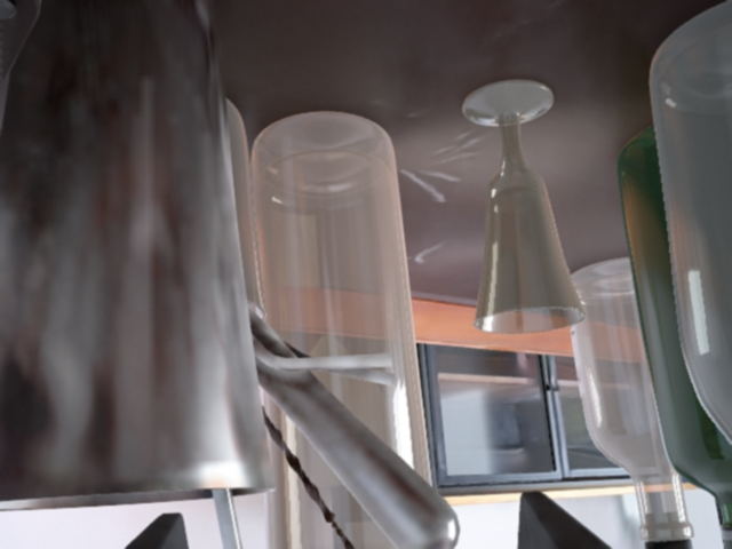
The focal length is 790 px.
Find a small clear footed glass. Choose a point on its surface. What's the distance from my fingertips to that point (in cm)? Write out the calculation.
Where the fingertips would meet: pixel (354, 535), depth ≈ 11.4 cm
Small clear footed glass: pixel (522, 272), depth ≈ 32.2 cm
Ahead = object depth - fingertip depth = 32.2 - 11.4 = 20.8 cm
Right of the fingertips ≈ 6.6 cm
Down from the fingertips ≈ -3.8 cm
Distance = sqrt(ahead^2 + right^2 + down^2) = sqrt(20.8^2 + 6.6^2 + (-3.8)^2) = 22.2 cm
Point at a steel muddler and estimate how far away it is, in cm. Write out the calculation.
Pixel: (360, 474)
Opposite edges: (335, 472), (373, 433)
Size in the image = sqrt((373 - 335)^2 + (472 - 433)^2) = 54 px
True size ≈ 2.0 cm
Distance = focal length * true size / size in the image = 790 * 2.0 / 54 = 29.3 cm
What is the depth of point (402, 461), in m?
0.292
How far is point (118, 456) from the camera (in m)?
0.184
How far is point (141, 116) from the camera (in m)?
0.222
